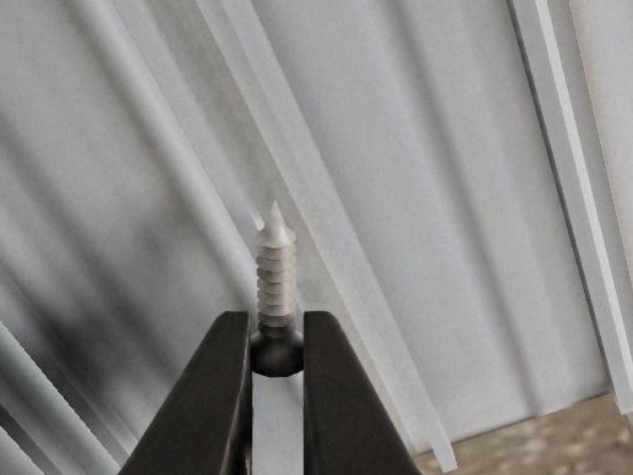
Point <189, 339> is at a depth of 4.8 inches.
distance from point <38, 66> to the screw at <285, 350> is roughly 1.5 inches
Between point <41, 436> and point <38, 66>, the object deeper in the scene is point <41, 436>.
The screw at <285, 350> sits 4.2 inches from the camera.
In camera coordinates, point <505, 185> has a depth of 4.4 inches.
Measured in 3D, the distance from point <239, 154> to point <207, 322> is 0.9 inches.
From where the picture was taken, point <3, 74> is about 3.8 inches away.
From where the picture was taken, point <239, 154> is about 4.2 inches away.
